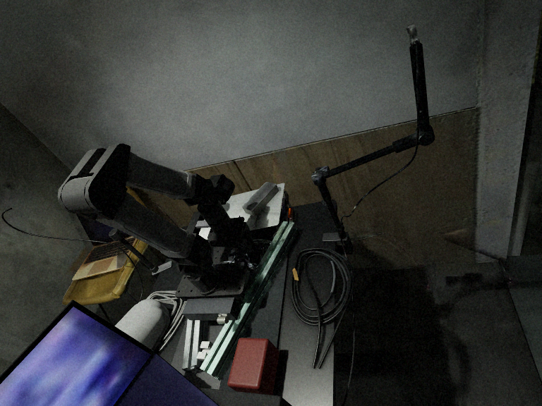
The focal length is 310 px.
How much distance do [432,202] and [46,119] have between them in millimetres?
1759

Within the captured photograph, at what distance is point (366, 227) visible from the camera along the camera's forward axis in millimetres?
1536

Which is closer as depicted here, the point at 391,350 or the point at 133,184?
the point at 133,184

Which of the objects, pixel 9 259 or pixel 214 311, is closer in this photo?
pixel 214 311

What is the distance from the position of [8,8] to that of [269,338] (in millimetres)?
1381

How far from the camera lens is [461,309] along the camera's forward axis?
1.446 metres

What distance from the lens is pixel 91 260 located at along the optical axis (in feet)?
4.998

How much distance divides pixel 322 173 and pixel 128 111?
0.983 meters

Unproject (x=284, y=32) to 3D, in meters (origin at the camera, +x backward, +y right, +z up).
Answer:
(-0.964, 0.042, 0.525)

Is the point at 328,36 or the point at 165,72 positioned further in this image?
the point at 165,72

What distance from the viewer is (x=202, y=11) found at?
0.966 meters

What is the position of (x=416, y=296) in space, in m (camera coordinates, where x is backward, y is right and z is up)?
(-1.565, 0.728, -0.467)

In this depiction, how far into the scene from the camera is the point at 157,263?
2.161 m

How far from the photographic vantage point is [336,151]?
124.8 cm

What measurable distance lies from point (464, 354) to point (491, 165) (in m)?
0.796

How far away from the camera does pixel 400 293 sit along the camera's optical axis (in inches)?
63.21

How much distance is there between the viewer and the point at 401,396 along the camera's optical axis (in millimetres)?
1304
